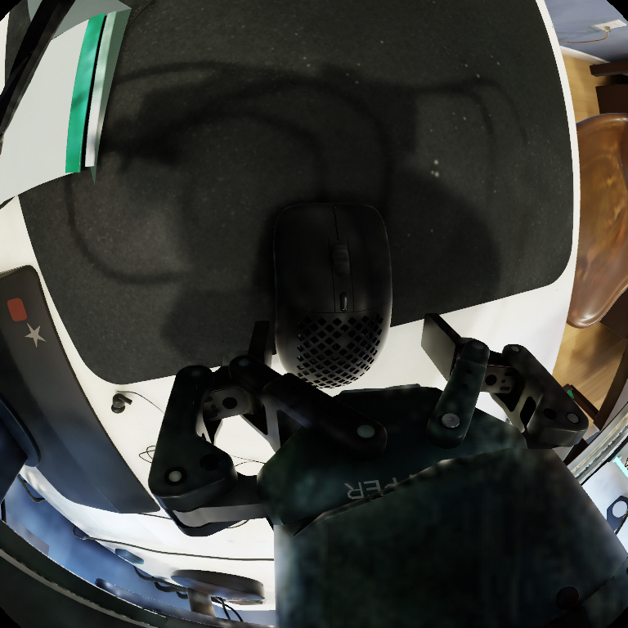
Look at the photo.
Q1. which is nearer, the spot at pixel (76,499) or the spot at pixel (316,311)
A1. The spot at pixel (316,311).

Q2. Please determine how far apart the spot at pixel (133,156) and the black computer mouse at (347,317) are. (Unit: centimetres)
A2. About 15 centimeters.

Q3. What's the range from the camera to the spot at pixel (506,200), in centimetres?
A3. About 16 centimeters.

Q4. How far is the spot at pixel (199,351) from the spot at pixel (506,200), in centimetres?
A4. About 23 centimeters.

